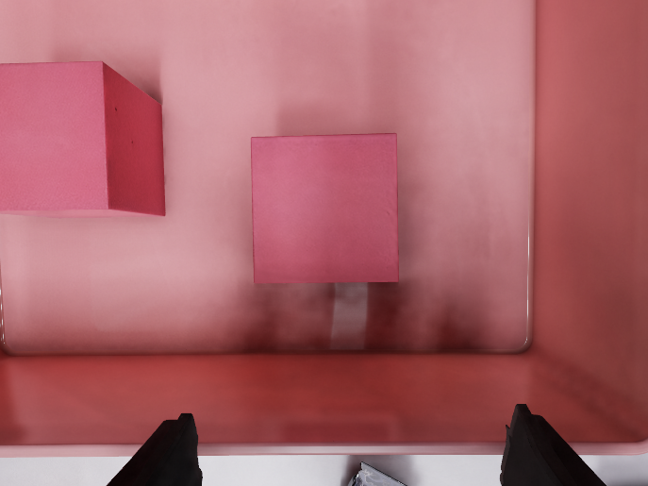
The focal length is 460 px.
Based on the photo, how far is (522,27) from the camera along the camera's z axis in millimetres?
241

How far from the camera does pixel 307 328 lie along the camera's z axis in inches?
9.74

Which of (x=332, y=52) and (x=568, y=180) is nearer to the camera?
(x=568, y=180)

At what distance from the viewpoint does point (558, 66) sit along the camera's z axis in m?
0.21

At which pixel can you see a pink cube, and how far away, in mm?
(36, 151), 195 mm

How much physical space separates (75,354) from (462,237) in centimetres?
22.2

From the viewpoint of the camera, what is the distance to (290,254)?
0.19m

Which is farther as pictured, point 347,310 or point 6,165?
point 347,310

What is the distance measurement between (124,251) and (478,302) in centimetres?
19.5

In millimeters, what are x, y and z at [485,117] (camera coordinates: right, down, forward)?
(85, -65, 241)

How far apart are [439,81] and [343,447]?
188 millimetres

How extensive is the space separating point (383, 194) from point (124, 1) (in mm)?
184

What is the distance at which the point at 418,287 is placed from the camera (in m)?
0.24

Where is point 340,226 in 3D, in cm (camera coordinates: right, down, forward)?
(0.7, -0.6, 18.6)

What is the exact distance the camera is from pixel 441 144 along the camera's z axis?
24.2 centimetres

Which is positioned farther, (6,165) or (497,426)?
(6,165)

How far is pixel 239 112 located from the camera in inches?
9.82

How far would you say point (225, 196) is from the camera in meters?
0.25
